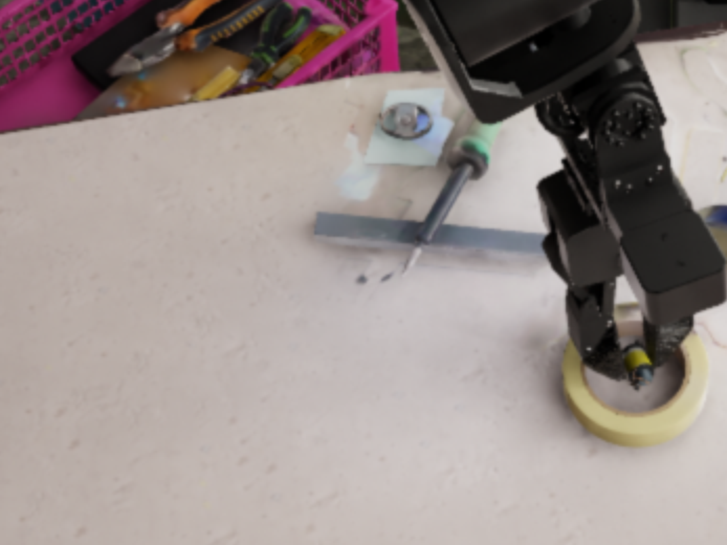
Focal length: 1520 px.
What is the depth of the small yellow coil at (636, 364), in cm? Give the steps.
Real size: about 3.0 cm
Endpoints: (628, 345), (646, 385)
Apparent size = sqrt((646 - 628)^2 + (385 - 345)^2) = 44 px
Depth = focal length * real size / apparent size = 1520 * 3.0 / 44 = 103.6 cm
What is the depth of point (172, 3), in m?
1.611
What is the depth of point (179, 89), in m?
1.545
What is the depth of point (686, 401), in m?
1.000
